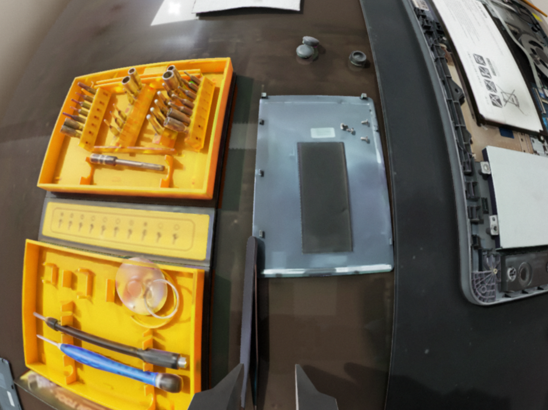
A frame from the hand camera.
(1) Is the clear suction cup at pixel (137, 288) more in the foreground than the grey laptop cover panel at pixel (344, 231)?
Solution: Yes
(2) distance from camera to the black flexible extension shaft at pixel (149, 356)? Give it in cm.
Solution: Close to 13 cm.
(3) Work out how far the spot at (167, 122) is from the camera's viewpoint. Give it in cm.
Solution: The depth is 15 cm.
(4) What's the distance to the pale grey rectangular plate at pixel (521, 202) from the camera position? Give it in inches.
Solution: Looks like 5 in.
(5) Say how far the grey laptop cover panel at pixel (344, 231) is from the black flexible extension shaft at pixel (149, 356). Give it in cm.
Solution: 14 cm or so.
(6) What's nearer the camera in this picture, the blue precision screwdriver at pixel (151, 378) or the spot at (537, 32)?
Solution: Going with the blue precision screwdriver at pixel (151, 378).
